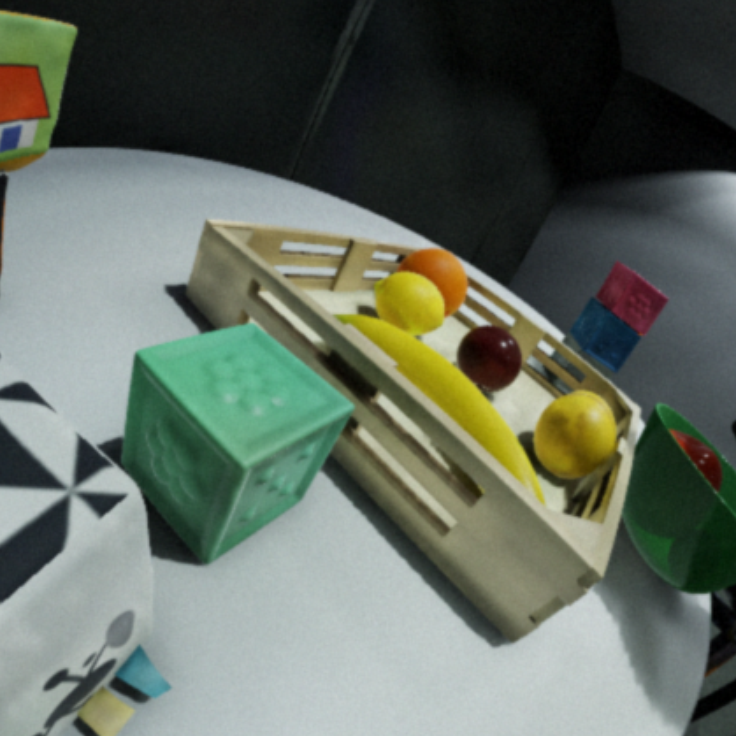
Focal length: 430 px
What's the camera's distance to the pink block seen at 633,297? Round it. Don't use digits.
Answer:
thirty-nine centimetres
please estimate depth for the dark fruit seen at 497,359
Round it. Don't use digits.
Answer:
thirty centimetres
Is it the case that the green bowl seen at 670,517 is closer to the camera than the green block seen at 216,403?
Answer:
no
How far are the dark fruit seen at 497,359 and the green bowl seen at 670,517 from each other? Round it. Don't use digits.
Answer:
sixteen centimetres
